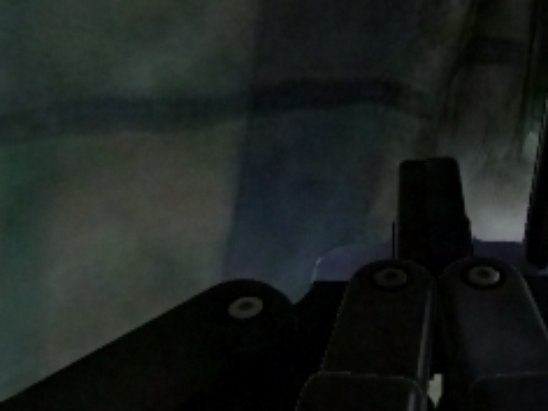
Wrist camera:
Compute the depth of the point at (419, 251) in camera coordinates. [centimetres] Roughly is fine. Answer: 10 centimeters
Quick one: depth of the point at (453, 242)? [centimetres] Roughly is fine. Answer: 10 centimeters
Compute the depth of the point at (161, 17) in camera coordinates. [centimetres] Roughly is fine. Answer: 20 centimeters
